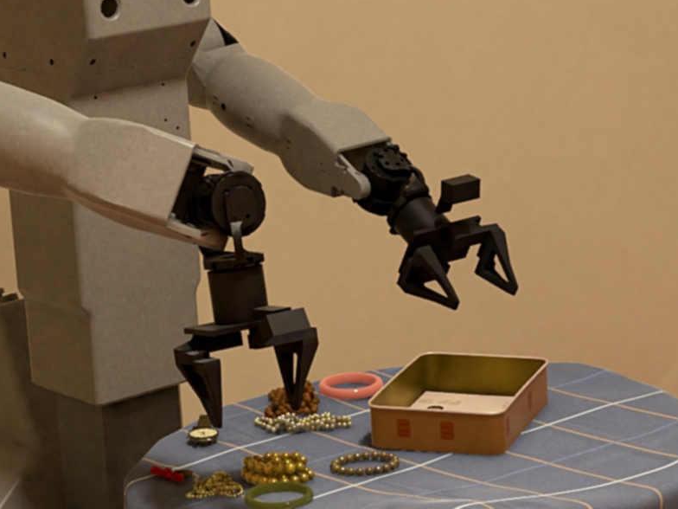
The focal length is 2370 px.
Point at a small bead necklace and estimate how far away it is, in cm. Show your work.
Position in the image: (222, 491)
Edges: (193, 485), (239, 484)
Size in pixels = sqrt((239 - 193)^2 + (485 - 484)^2) = 46 px
Physical size: about 4.8 cm
Depth = focal length * physical size / size in pixels = 2370 * 4.8 / 46 = 247.3 cm
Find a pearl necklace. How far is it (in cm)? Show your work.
Position in the image: (313, 420)
Edges: (253, 423), (351, 420)
Size in pixels = sqrt((351 - 253)^2 + (423 - 420)^2) = 98 px
Physical size: about 11.2 cm
Depth = focal length * physical size / size in pixels = 2370 * 11.2 / 98 = 270.9 cm
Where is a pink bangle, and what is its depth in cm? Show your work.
Position in the image: (343, 394)
Edges: (319, 388), (382, 383)
Size in pixels = sqrt((382 - 319)^2 + (388 - 383)^2) = 63 px
Physical size: about 7.5 cm
Depth = focal length * physical size / size in pixels = 2370 * 7.5 / 63 = 282.1 cm
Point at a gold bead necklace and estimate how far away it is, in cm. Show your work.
Position in the image: (287, 471)
Edges: (242, 469), (308, 467)
Size in pixels = sqrt((308 - 242)^2 + (469 - 467)^2) = 66 px
Physical size: about 7.0 cm
Depth = focal length * physical size / size in pixels = 2370 * 7.0 / 66 = 251.4 cm
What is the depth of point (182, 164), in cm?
237.8
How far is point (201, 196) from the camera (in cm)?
236.8
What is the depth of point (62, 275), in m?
2.914
